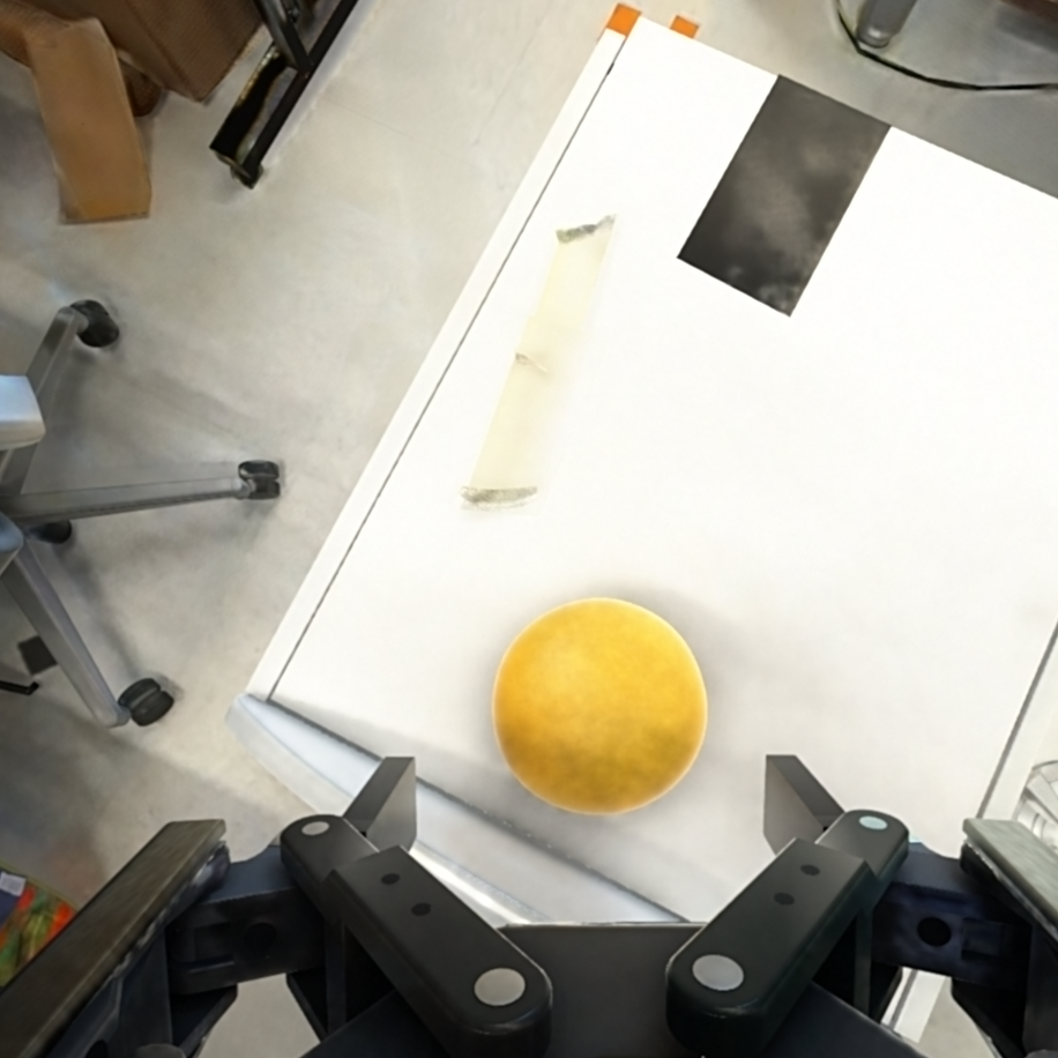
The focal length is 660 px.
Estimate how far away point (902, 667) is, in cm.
23.1
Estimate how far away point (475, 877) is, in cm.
17.6
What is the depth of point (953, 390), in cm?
24.2
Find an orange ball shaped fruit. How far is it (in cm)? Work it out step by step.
Pixel: (600, 712)
Endpoints: (599, 598), (599, 814)
Size in pixels = 814 − 598 = 216 px
True size ≈ 6.0 cm
Distance from the camera = focal length × true size / size in pixels = 660 × 6.0 / 216 = 18.3 cm
